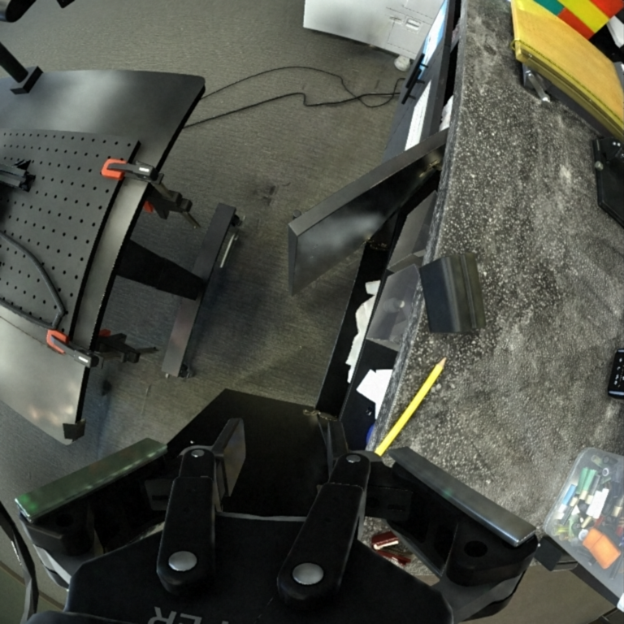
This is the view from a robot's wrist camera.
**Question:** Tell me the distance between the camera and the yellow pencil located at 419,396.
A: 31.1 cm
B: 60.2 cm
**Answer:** A

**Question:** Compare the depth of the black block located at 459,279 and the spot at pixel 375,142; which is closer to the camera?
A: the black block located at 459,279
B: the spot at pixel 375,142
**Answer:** A

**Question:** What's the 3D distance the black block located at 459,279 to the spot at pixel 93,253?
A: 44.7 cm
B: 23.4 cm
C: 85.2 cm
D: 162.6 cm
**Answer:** A

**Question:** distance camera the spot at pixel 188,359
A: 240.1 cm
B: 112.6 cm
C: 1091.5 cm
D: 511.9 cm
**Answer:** B

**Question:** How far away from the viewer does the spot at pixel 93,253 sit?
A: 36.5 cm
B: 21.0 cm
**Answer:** A

